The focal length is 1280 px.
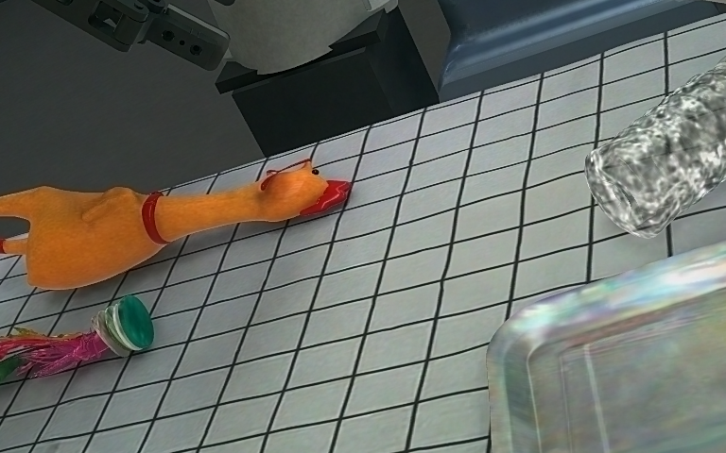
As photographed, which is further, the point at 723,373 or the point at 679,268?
the point at 679,268

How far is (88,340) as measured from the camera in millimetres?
877

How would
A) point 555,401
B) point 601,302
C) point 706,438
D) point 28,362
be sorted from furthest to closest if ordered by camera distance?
point 28,362, point 601,302, point 555,401, point 706,438

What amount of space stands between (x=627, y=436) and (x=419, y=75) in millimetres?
724

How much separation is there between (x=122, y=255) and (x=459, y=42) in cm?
39.9

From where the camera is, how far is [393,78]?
3.990 feet

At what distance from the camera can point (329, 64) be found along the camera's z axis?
117.4 cm

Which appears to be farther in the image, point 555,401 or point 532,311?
point 532,311

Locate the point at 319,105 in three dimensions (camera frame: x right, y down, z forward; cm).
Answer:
(-4.0, -11.4, 120.0)

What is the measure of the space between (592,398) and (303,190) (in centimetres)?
34.4

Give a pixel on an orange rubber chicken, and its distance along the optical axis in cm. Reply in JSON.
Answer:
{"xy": [102, 249], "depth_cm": 95.5}

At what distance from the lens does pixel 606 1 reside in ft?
3.71

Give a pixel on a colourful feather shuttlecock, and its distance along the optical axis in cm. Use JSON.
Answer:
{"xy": [128, 314], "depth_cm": 87.0}

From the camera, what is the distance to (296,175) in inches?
36.94

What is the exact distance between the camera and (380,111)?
119.3 cm

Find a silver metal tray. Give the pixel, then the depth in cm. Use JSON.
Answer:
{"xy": [691, 363], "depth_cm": 63.7}

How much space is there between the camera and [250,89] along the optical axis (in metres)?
1.20

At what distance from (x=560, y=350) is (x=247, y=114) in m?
0.60

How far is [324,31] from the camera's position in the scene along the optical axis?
46.13 inches

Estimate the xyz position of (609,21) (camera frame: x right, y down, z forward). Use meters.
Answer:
(0.214, -0.179, 1.121)
